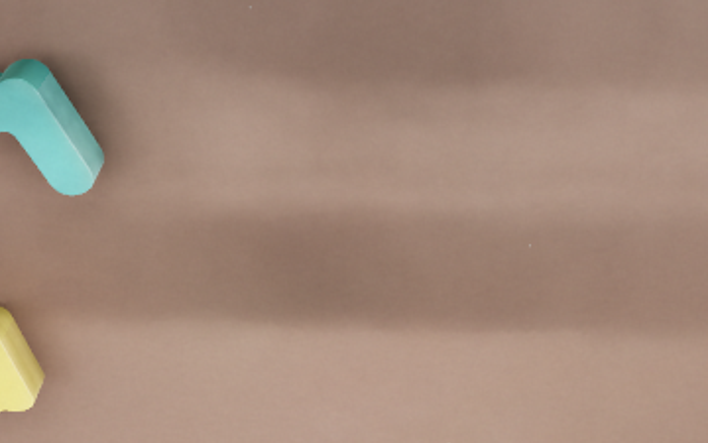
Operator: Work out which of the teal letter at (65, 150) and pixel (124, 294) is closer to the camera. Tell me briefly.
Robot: The teal letter at (65, 150) is nearer the lens.
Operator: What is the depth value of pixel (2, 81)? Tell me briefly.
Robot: It's roughly 0.185 m from the lens.
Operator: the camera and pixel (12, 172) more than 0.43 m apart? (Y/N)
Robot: N
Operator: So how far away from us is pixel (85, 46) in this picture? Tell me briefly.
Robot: I'd say 0.189 m.
